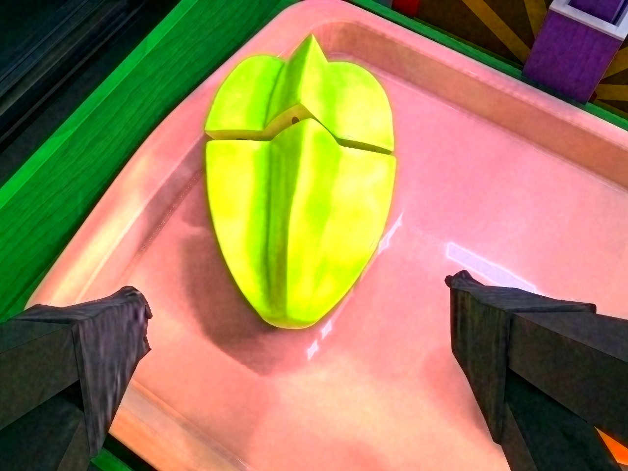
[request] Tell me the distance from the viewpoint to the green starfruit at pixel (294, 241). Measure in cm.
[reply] It's roughly 15.5 centimetres from the lens.
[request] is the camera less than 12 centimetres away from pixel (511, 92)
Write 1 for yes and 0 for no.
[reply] 0
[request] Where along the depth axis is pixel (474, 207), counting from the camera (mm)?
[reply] About 199 millimetres.
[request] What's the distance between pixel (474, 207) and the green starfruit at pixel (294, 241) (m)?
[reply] I get 0.069 metres.
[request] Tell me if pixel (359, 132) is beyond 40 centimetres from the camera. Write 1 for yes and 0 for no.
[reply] 0
